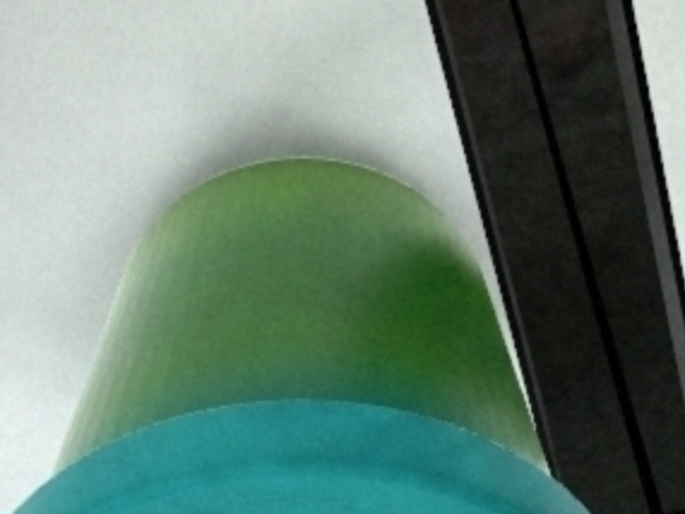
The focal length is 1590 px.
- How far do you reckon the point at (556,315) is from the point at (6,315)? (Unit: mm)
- 924 mm
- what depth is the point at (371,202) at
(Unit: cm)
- 20.1 cm
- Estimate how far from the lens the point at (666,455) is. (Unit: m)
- 1.197 m
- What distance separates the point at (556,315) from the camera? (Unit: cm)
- 112.8 cm
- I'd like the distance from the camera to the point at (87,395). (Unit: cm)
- 18.1 cm
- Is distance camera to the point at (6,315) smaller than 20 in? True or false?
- true
